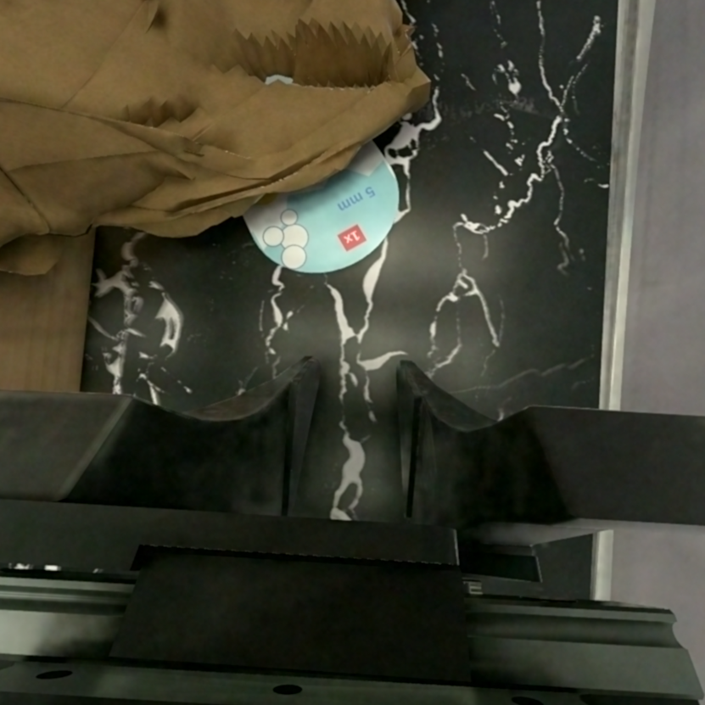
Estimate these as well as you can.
**Distance of pixel <217, 88> from camera < 20 cm? (Y/N)**
Y

**I want to know how far pixel <555, 313> is from the camera.**
15.4 cm

**Who is nearer to the camera, pixel <692, 233> or pixel <503, 127>?**
Pixel <692, 233>

**From where this photo was taken, how far away is pixel <129, 209>?**
13.2 cm

**From this vantage point, how far off is pixel <672, 92>?**
16.2 cm

**Camera-to-pixel <422, 487> range?**
9.4 cm

